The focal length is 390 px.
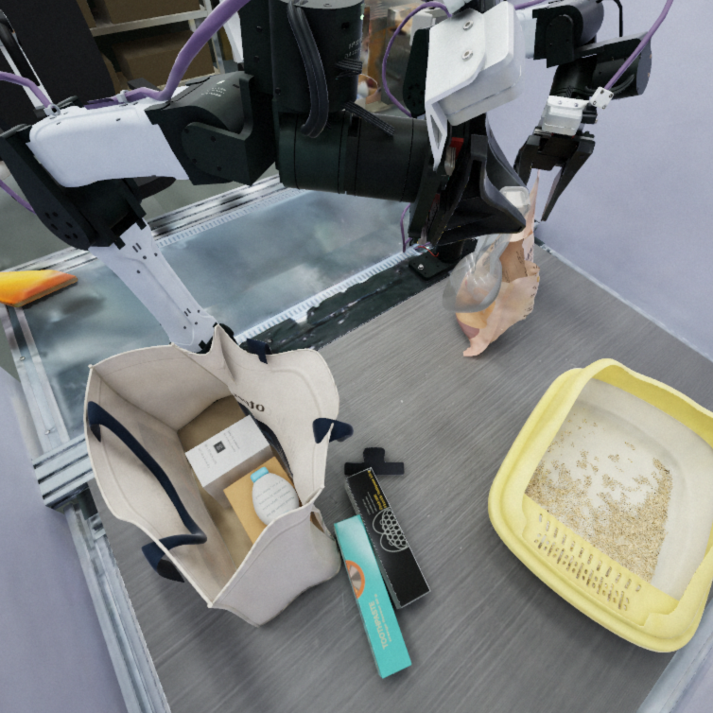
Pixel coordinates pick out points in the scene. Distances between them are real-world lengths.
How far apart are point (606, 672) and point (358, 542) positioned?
0.365m

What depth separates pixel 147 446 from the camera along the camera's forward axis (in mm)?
544

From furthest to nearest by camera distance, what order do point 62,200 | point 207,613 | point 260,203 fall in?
point 260,203
point 207,613
point 62,200

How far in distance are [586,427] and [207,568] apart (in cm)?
66.2

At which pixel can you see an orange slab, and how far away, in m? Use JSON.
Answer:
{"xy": [8, 285], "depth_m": 0.843}

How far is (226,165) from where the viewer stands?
289 mm

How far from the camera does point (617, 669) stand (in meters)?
0.520

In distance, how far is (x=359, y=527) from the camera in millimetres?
564

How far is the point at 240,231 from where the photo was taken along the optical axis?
99.7 cm

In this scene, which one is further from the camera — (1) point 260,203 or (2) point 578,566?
(1) point 260,203

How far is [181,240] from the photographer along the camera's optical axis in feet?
3.179

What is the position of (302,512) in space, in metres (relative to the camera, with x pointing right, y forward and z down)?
(-0.054, 0.389, 0.155)

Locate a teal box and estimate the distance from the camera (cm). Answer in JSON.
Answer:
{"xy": [383, 640], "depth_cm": 49.0}

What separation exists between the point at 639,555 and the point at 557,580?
19.3 centimetres

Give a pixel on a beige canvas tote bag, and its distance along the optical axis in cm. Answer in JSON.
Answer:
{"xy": [165, 406], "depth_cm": 60.5}

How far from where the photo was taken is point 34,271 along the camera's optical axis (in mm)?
872

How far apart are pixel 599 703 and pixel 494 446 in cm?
34.9

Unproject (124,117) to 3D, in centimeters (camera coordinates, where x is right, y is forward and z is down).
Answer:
(-18.5, 30.9, -19.0)

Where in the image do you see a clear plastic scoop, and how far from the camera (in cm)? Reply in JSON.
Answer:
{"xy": [481, 282], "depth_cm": 42.5}

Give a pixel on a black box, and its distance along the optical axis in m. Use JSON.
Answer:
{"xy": [381, 525], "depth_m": 0.568}

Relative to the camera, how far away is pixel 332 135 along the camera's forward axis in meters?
0.270
